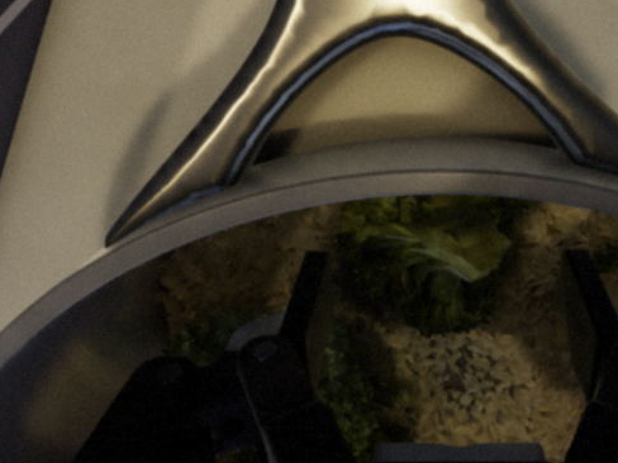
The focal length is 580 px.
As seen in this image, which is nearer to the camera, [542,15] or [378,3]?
[378,3]

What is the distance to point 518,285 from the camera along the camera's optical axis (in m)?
0.19

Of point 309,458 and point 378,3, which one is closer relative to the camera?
point 378,3

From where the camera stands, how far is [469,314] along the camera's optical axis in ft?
0.58

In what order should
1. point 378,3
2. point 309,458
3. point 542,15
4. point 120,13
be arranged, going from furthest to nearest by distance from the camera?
1. point 120,13
2. point 542,15
3. point 309,458
4. point 378,3

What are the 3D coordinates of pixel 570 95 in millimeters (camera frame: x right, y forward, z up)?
(40, 83, 21)

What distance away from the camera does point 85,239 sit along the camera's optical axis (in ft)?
0.77

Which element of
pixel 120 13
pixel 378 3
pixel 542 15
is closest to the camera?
pixel 378 3

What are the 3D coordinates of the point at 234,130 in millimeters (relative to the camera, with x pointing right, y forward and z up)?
(-11, 92, 15)

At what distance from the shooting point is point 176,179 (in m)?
0.10

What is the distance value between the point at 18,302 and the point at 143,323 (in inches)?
2.83

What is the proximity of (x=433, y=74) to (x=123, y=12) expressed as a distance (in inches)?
5.47

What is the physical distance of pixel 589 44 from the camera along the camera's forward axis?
17.8 centimetres

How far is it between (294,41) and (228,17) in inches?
4.74

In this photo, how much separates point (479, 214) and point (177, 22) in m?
0.12

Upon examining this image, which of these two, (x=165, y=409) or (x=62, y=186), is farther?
(x=62, y=186)

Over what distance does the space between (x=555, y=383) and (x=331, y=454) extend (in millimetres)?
131

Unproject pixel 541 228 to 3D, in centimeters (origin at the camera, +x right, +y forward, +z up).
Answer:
(7.5, 17.7, 0.1)

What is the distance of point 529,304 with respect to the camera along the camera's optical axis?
19.5 centimetres

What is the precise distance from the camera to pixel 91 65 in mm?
210

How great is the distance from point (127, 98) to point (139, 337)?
8.0cm

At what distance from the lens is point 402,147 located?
9.5 centimetres

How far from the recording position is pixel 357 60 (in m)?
0.10
